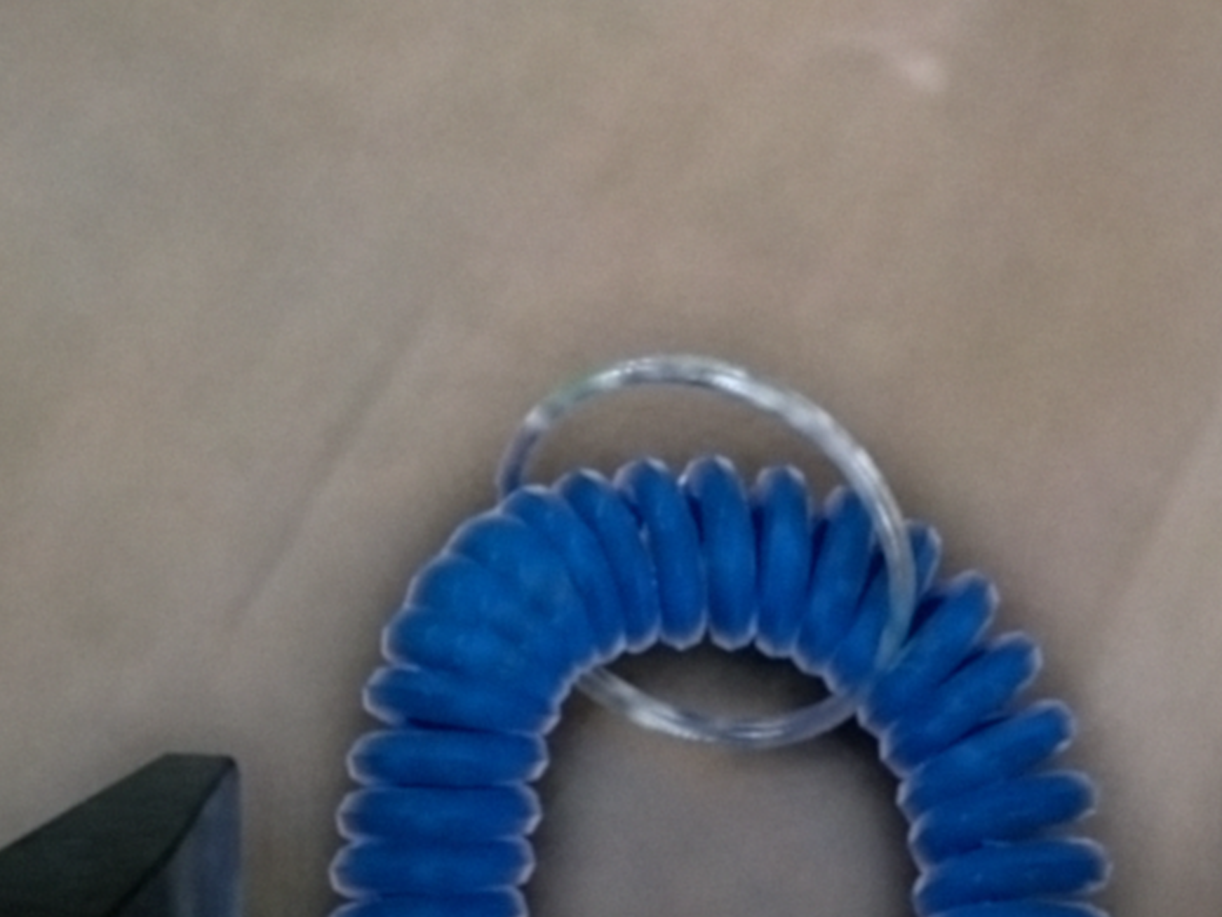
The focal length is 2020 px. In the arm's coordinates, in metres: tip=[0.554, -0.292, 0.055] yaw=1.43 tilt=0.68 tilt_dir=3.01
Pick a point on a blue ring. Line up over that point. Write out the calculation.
Blue ring: pixel (501, 572)
Going straight down, the gripper lands at: (743, 885)
Gap right in the image ≈ -0.014 m
Gap up in the image ≈ 0.014 m
Image right, in the arm's axes = (cos(yaw), sin(yaw)) = (cos(1.43), sin(1.43)) = (0.140, 0.990)
Image up, in the arm's axes = (-sin(yaw), cos(yaw)) = (-0.990, 0.140)
Move = gap right × image right + gap up × image up = -0.014 × (0.140, 0.990) + 0.014 × (-0.990, 0.140) = (-0.016, -0.012) m
Goal = tip + move = (0.554, -0.292) + (-0.016, -0.012) = (0.538, -0.304) m
Distance to move = √((-0.016)² + (-0.012)²) = 0.02000 m
Already lined up (within 0.02 m)? 0.02000 ≥ 0.02, so no
